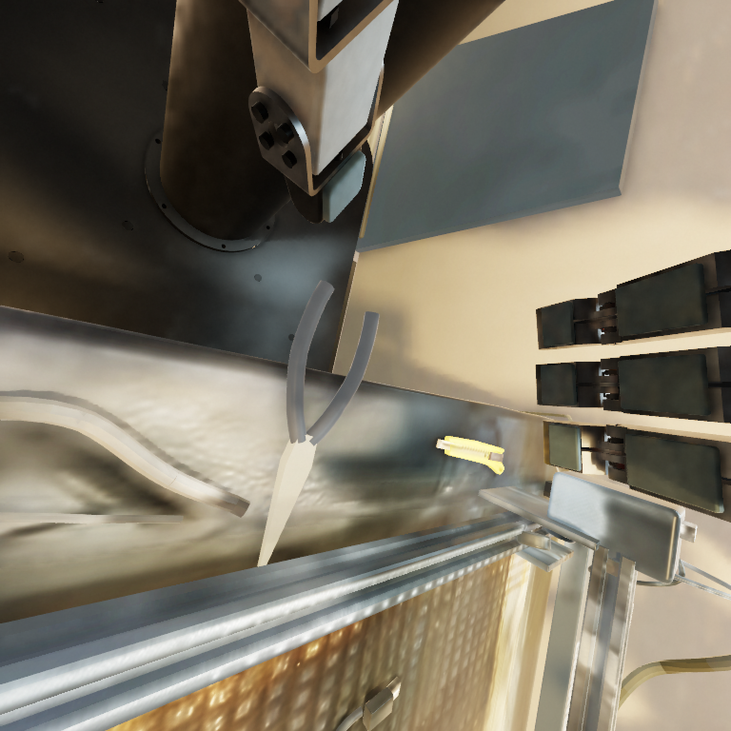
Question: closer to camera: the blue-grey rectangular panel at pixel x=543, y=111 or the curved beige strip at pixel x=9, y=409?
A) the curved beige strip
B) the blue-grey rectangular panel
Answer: A) the curved beige strip

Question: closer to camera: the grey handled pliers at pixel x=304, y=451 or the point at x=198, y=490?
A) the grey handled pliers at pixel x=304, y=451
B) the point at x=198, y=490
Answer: B) the point at x=198, y=490

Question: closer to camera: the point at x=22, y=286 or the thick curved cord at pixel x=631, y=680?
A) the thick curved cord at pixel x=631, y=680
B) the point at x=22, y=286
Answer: A) the thick curved cord at pixel x=631, y=680

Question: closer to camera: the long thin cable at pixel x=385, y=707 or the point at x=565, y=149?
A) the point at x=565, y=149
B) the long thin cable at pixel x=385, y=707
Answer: B) the long thin cable at pixel x=385, y=707

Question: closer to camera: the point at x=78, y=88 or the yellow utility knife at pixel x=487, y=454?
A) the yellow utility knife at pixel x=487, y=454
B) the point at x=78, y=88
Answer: A) the yellow utility knife at pixel x=487, y=454

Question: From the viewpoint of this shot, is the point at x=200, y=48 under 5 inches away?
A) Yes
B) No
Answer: B) No

